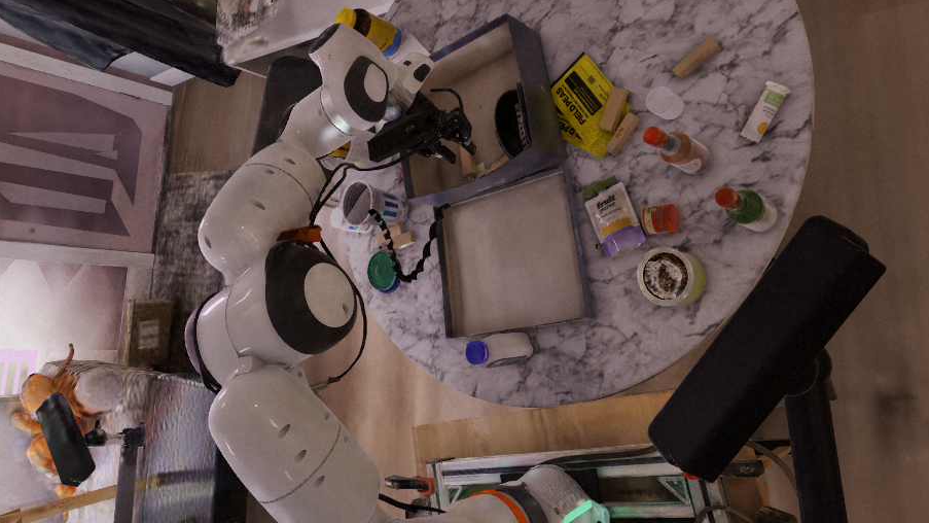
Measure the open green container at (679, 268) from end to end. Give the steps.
Physical size ≈ 10.1 cm
Opposite edges: (637, 276), (705, 276)
Size in pixels = 705 − 637 = 68 px
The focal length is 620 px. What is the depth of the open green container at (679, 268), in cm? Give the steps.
Depth = focal length × physical size / size in pixels = 620 × 10.1 / 68 = 92.1 cm
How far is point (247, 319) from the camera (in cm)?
63.3
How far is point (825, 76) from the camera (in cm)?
156.4
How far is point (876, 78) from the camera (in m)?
1.493
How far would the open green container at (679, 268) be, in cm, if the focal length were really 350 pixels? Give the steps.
Depth = focal length × physical size / size in pixels = 350 × 10.1 / 68 = 52.0 cm
